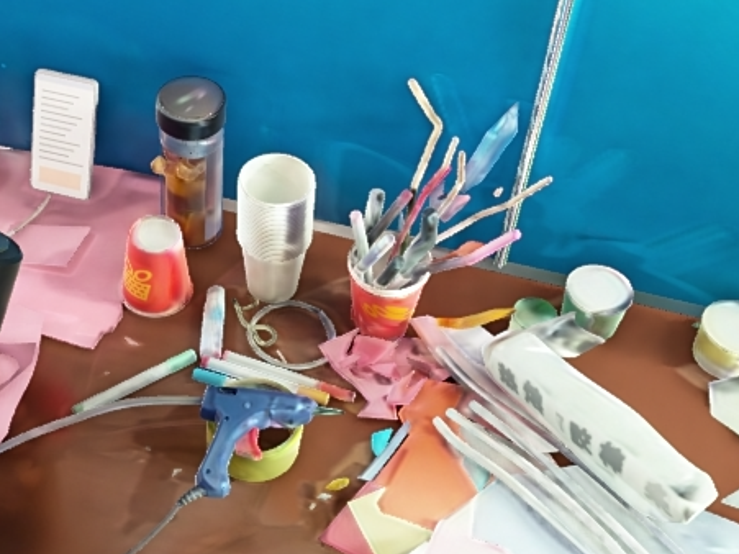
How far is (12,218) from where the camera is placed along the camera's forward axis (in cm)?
136.8

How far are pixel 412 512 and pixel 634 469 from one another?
199 millimetres

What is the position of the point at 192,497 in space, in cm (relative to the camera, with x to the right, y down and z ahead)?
(-15.4, 19.1, 110.5)

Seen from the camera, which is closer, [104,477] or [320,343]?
[104,477]

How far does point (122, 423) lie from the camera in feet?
3.99

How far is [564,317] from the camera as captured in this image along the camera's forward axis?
1.28 meters

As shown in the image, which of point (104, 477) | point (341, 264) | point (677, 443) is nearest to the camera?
point (104, 477)

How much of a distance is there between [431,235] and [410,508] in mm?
260

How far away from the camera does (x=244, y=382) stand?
120.7 centimetres

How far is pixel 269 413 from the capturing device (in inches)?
45.68

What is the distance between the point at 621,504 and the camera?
1.19m

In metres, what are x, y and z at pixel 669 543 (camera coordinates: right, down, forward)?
(0.260, 0.233, 1.167)

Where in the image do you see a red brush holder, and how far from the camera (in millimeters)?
[367, 287], 1236 millimeters

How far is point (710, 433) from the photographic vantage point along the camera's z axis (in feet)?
4.21

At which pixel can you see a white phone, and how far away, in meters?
[61,169], 1.385 meters

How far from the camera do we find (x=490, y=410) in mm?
1252

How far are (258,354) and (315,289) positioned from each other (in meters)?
0.11

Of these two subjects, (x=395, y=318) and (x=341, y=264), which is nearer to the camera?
(x=395, y=318)

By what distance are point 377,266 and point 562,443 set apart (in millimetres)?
252
